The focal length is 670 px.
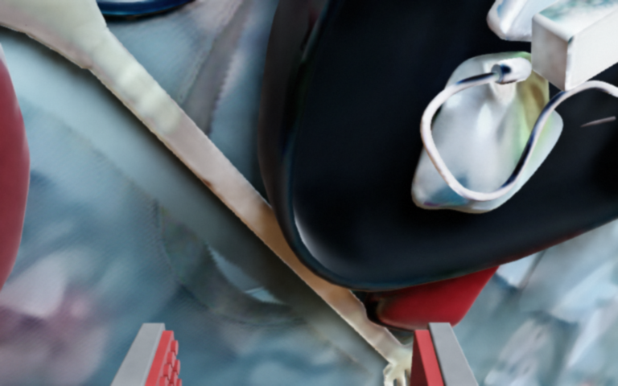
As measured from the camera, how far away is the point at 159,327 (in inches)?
5.60

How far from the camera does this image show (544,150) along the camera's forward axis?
33.2cm

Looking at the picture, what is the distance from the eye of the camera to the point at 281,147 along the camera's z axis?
0.825 feet

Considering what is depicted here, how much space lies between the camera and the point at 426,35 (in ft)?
0.95

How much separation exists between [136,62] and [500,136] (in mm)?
162

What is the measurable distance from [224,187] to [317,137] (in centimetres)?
4.9

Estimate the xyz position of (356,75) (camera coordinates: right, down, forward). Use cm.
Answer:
(2.0, -5.0, 28.5)

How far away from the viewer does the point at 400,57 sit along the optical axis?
29.0 cm

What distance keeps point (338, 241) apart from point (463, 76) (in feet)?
0.32

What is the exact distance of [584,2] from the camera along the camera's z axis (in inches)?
10.41

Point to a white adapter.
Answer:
(562, 33)

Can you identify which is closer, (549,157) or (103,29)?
(103,29)

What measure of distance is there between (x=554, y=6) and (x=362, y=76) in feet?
0.27

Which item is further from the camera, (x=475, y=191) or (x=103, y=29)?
(x=475, y=191)

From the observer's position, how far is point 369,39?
0.28 metres

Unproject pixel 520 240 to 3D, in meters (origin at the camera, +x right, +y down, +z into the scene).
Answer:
(0.114, 0.025, 0.362)

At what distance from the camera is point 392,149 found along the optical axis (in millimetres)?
318

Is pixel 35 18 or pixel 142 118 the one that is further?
pixel 142 118
